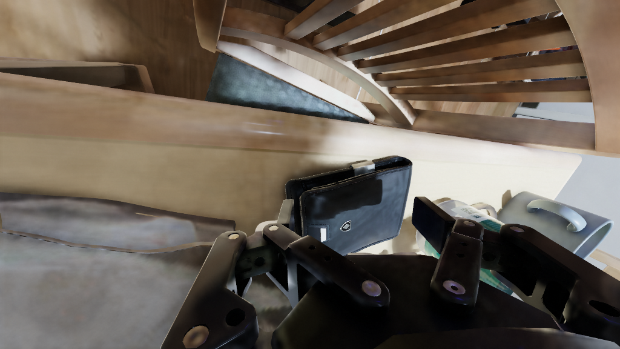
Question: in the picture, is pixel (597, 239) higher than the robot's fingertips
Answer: No.

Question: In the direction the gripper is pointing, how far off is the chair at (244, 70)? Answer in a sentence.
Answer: Looking down the gripper's axis, the fingertips are behind the chair at (244, 70) by 300 mm.

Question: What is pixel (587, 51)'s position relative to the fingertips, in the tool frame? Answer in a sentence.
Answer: The three-part move needed to put the fingertips on pixel (587, 51) is 176 mm right, 110 mm up and 25 mm forward.

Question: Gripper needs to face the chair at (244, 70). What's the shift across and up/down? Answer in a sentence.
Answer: In the wrist camera view, aligning the jaws with the chair at (244, 70) takes a move of 154 mm left and 140 mm up.

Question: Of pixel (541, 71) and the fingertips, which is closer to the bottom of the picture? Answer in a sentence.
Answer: The fingertips are nearer the bottom of the picture than pixel (541, 71).

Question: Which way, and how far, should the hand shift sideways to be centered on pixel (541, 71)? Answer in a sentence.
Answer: To line the gripper up with pixel (541, 71), it needs to move 189 mm right.

